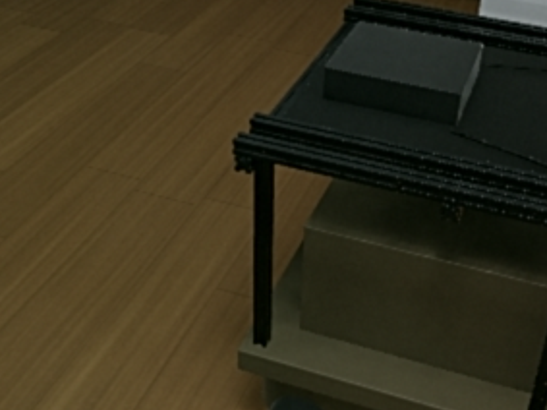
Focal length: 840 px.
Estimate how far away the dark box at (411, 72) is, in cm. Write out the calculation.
True size ≈ 27.2 cm
Endpoints: (332, 57), (473, 85)
Apparent size = √((473 - 332)² + (85 - 57)²) = 144 px
Distance = focal length × true size / apparent size = 840 × 27.2 / 144 = 158.7 cm
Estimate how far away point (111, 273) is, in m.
2.293
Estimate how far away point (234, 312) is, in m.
2.194
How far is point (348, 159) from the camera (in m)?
1.382
